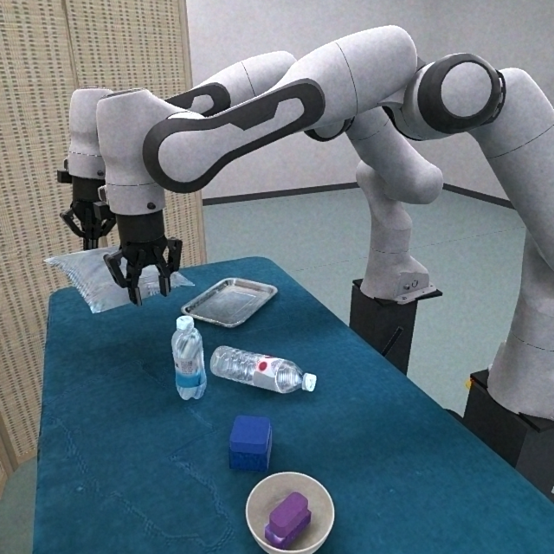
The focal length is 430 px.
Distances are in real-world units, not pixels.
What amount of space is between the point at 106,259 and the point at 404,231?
778mm

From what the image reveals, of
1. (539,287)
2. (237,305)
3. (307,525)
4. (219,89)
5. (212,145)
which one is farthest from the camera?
(237,305)

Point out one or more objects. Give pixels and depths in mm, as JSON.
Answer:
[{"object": "large clear bottle", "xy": [222, 362], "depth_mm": 877}, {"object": "purple block", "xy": [283, 525], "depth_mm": 553}, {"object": "silver metal tray", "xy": [243, 300], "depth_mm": 1228}, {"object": "small clear water bottle", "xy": [191, 383], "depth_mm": 826}, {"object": "blue block", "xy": [244, 431], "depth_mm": 697}]

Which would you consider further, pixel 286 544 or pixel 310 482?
pixel 310 482

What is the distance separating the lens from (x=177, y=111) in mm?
640

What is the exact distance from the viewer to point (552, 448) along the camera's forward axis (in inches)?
33.30

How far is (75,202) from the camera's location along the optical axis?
90.9 cm

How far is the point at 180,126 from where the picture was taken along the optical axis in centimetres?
55.2

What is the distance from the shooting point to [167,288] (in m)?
0.783

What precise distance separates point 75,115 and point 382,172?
693 millimetres

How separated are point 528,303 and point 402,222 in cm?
45.1

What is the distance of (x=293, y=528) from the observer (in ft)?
1.871

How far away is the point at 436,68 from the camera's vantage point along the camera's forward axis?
0.572 meters

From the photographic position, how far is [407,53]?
608 mm

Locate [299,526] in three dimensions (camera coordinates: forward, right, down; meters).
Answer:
(0.581, 0.031, 0.337)

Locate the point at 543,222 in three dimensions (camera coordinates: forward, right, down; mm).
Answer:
(665, 412, -85)

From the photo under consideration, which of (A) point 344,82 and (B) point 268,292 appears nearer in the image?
(A) point 344,82

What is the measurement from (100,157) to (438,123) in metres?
0.653
